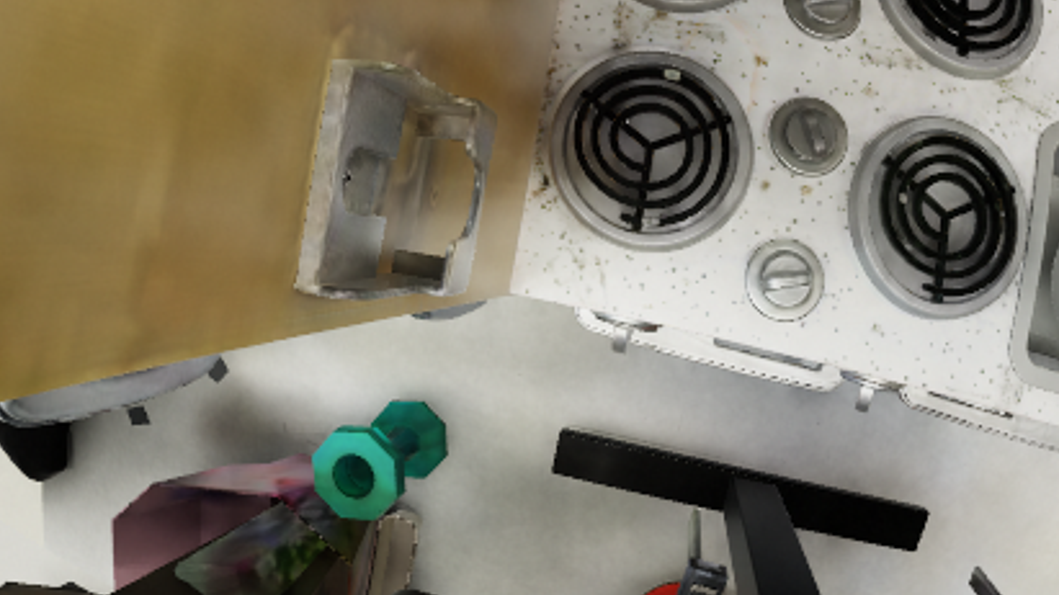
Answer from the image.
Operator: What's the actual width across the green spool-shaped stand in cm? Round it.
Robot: 11 cm
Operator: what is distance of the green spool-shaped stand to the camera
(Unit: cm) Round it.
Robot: 99 cm
